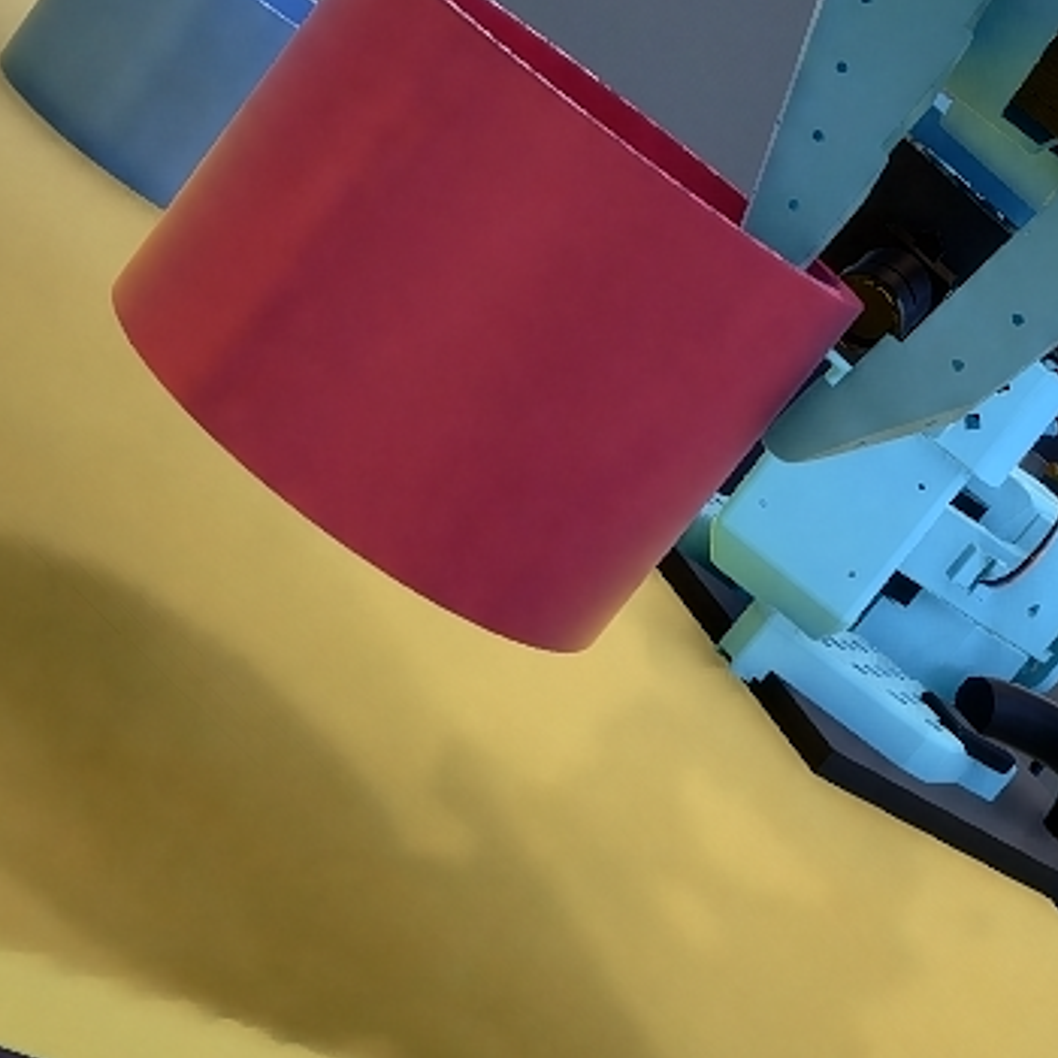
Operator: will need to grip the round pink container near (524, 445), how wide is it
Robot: 7.6 cm
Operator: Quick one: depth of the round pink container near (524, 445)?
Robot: 27.8 cm
